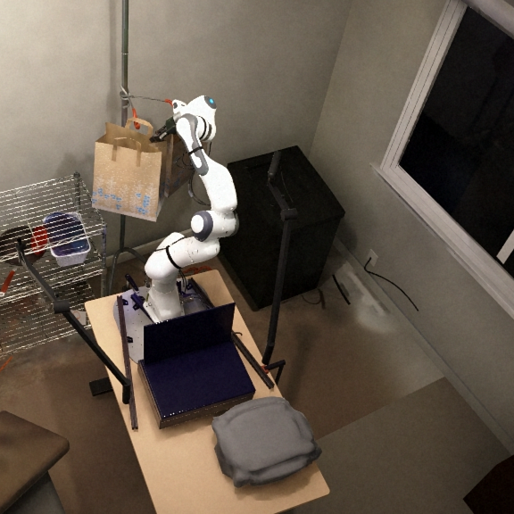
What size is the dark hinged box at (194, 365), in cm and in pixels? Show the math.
Actual span ~ 43.5 cm
Edge pixels: (141, 380), (239, 354)
Span in pixels = sqrt((239 - 141)**2 + (380 - 354)**2) = 101 px
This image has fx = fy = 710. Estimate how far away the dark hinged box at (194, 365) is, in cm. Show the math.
Depth = focal length * actual span / span in pixels = 710 * 43.5 / 101 = 305.8 cm
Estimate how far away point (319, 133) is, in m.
4.470
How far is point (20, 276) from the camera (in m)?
4.135
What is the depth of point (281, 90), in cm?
406.1
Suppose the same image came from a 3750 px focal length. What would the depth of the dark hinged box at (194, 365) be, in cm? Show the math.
Depth = focal length * actual span / span in pixels = 3750 * 43.5 / 101 = 1615.1 cm
